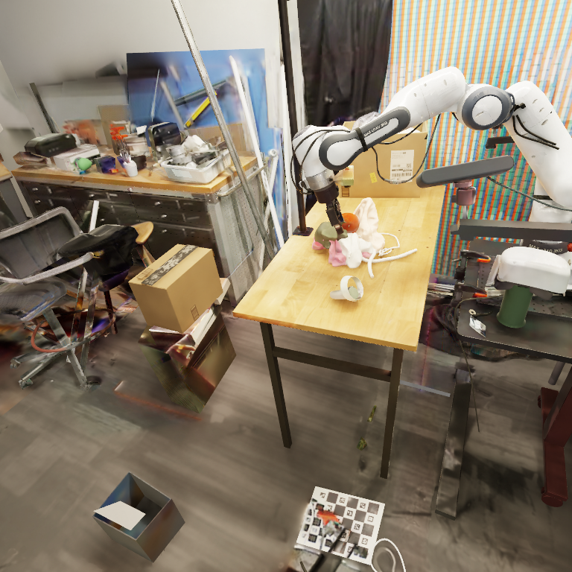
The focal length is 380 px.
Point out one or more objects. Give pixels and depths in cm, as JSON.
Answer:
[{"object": "white cloth", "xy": [356, 249], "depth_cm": 142.2}, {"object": "headset", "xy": [536, 275], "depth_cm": 104.2}, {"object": "pale peach cloth bag", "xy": [367, 234], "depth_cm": 146.3}, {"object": "pink cloth", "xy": [334, 255], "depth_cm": 144.3}, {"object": "controller", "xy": [350, 293], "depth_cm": 121.2}, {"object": "closed cardboard box", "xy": [183, 281], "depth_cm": 166.5}]

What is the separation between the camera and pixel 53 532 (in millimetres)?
1623

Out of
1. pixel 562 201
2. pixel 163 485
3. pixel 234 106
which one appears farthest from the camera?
pixel 234 106

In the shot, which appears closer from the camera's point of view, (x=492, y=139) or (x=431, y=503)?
(x=492, y=139)

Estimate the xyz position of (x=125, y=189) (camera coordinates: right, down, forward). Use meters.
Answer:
(-0.992, -0.596, 2.365)

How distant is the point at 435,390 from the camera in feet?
6.530

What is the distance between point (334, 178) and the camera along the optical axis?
3.975 feet

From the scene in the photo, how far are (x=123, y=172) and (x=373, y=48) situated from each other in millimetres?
1644

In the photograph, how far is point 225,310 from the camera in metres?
2.746

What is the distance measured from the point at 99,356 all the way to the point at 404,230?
204.5 cm

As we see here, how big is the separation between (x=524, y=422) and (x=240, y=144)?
2.295 m

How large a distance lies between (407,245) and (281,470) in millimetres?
1140

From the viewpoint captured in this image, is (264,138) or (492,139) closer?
(492,139)

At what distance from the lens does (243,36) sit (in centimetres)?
228.6

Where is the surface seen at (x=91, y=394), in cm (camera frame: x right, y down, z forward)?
(-113.5, 63.2, 223.0)

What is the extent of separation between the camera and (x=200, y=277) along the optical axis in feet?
5.803

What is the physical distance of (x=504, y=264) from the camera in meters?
1.082

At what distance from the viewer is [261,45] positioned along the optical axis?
89.36 inches
